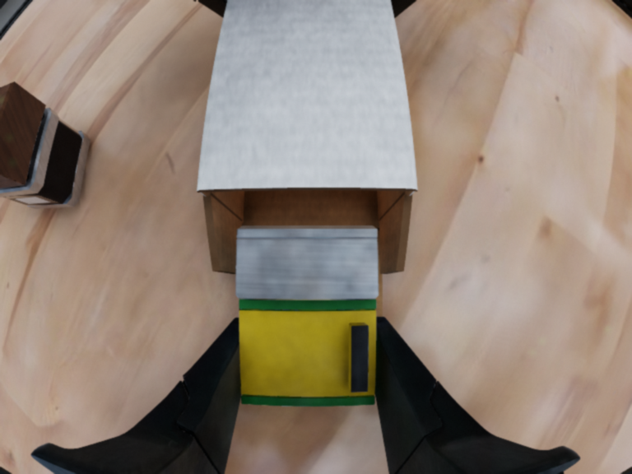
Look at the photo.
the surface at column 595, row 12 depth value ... 17 cm
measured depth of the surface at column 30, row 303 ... 14 cm
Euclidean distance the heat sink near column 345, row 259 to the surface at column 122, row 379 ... 13 cm
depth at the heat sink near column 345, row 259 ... 9 cm
